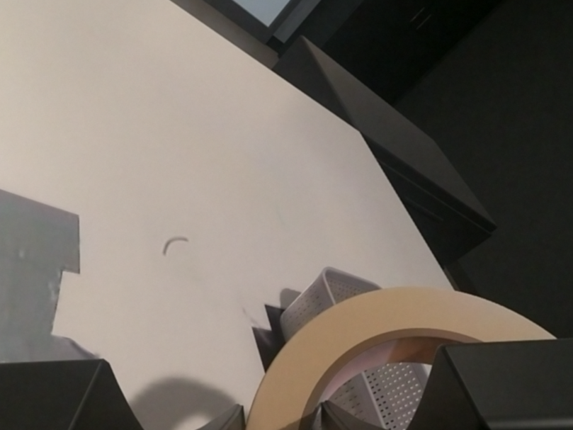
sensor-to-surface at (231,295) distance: 37.3 centimetres
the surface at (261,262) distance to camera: 43.4 centimetres
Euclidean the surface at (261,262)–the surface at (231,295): 6.7 centimetres
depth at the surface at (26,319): 24.2 centimetres
